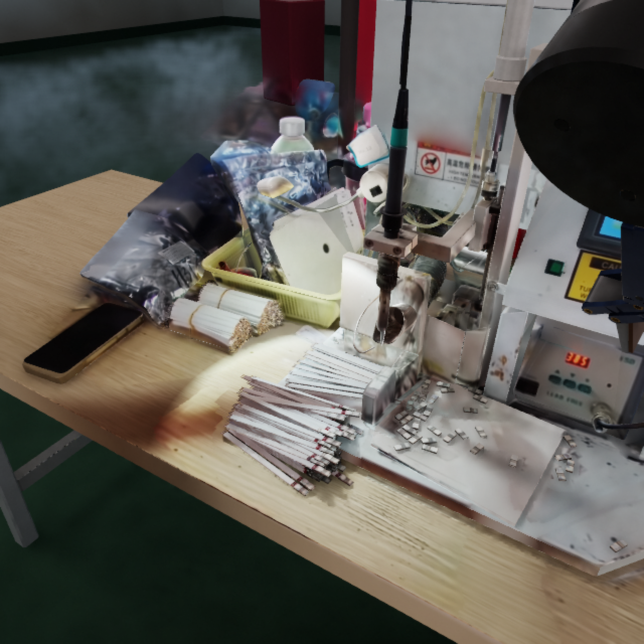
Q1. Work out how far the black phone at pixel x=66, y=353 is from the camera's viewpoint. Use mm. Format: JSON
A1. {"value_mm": 729}

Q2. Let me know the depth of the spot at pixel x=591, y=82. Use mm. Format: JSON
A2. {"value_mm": 134}

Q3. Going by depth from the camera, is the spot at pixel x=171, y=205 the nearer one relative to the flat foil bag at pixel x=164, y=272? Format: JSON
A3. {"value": false}

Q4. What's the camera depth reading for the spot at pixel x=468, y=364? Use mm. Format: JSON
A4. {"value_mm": 651}

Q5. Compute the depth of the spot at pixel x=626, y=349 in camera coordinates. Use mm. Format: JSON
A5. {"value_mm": 435}

